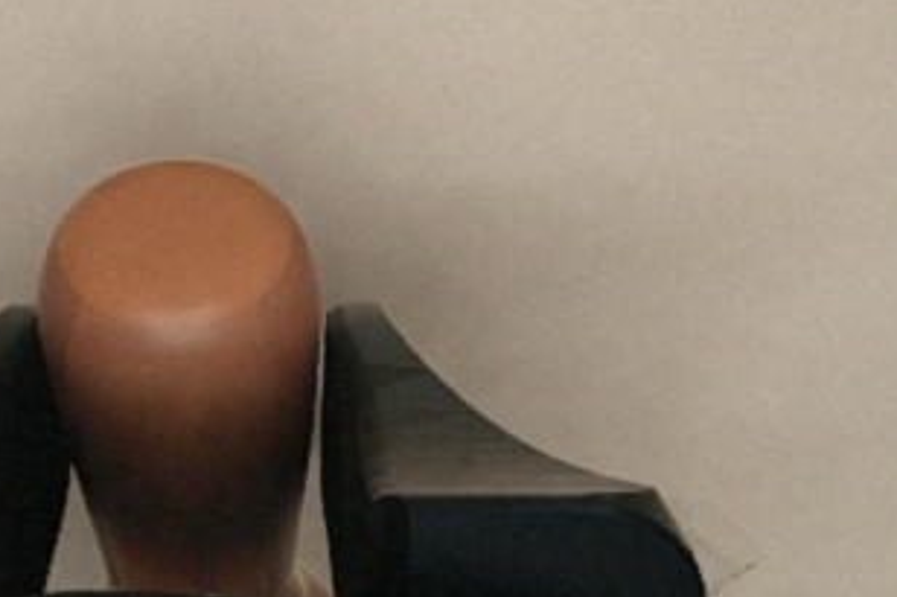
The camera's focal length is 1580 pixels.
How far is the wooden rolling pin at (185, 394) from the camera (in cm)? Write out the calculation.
True span ~ 2.6 cm
Endpoints: (55, 400), (316, 388)
Span in the image = sqrt((316 - 55)**2 + (400 - 388)**2) = 261 px
Distance = focal length * true span / span in the image = 1580 * 2.6 / 261 = 15.7 cm
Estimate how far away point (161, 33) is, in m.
0.257
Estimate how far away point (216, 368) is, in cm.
14.6
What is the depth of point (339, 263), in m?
0.301
